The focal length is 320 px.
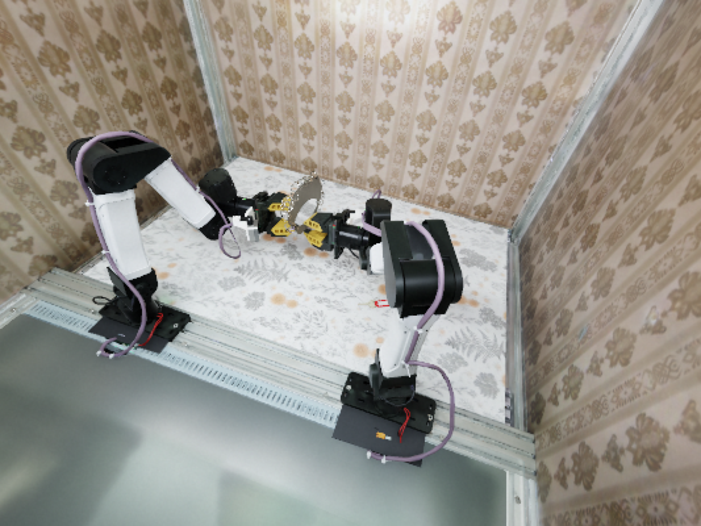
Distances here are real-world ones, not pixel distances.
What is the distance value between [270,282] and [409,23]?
2.650ft

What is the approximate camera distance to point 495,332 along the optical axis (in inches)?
31.98

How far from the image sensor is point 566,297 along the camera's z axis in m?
0.674

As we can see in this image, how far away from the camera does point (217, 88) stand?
1196 millimetres

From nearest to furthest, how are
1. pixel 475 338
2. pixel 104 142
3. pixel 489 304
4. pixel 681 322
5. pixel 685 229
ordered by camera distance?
pixel 681 322 < pixel 685 229 < pixel 104 142 < pixel 475 338 < pixel 489 304

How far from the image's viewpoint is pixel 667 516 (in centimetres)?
32.0

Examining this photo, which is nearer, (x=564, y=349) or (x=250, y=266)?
(x=564, y=349)

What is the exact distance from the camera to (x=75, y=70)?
0.808 meters

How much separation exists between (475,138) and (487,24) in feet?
0.979

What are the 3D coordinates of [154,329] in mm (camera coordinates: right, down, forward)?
(-442, 152, 758)

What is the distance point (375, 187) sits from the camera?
1249 millimetres

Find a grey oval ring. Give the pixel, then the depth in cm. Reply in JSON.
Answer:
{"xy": [305, 192], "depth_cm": 72.8}

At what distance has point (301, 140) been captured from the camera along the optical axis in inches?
48.45

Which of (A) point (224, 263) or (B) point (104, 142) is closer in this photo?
(B) point (104, 142)

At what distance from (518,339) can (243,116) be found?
48.90 inches

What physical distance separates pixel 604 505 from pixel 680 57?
748 mm

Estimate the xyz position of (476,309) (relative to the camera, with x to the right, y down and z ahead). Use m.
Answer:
(0.357, 0.131, 0.860)

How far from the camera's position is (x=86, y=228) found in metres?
0.942
